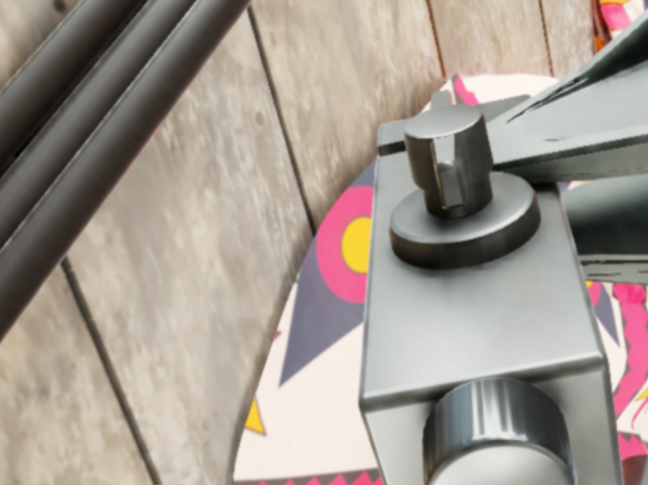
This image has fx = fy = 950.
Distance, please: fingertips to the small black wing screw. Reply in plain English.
Distance from the fingertips to the small black wing screw: 3.7 centimeters.
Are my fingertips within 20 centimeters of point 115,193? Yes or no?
no
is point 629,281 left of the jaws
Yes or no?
no
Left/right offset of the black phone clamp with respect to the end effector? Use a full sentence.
For the fingers to line up with the black phone clamp, the hand should shift 0.3 centimeters left.
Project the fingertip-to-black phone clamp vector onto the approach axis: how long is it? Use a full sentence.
Looking down the gripper's axis, the fingertips are behind the black phone clamp by 1.0 centimeters.
